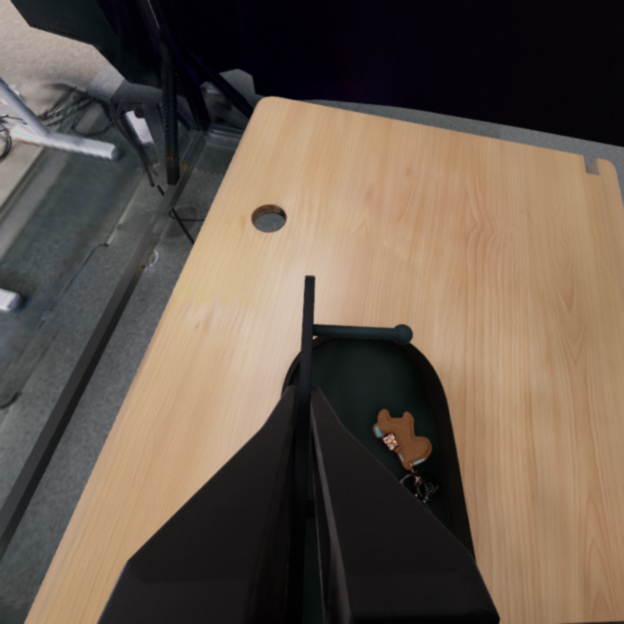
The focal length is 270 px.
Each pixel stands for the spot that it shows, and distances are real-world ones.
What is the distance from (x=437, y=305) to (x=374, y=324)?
0.09 m

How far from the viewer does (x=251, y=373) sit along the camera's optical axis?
0.31m

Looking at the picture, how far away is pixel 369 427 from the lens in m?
0.27

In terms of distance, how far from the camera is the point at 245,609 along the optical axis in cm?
3.4

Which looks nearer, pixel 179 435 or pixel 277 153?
pixel 179 435

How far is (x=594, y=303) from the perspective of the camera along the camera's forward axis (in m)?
0.36

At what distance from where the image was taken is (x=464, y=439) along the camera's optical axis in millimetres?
296

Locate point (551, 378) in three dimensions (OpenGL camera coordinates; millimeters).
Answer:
(283, -78, -322)

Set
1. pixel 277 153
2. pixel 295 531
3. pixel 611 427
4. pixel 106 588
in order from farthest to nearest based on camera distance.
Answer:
pixel 277 153 > pixel 611 427 > pixel 106 588 > pixel 295 531

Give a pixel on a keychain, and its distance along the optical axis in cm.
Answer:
(393,429), 26.3 cm

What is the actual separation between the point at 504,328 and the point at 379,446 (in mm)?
222

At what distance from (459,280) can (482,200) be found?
0.15 meters

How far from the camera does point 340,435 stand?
0.07 metres

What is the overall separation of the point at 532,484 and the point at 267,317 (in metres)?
0.34

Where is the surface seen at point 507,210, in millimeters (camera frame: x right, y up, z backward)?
(291, 151, -405)

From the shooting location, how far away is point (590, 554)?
265mm

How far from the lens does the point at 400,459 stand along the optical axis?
25.5 centimetres

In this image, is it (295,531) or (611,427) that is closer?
(295,531)
